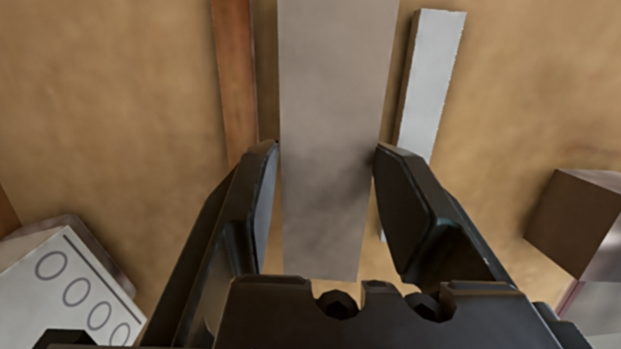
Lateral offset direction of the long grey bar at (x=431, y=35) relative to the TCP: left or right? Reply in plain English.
Should be right.

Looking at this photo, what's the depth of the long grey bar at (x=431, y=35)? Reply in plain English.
Roughly 10.7 cm from the viewpoint.

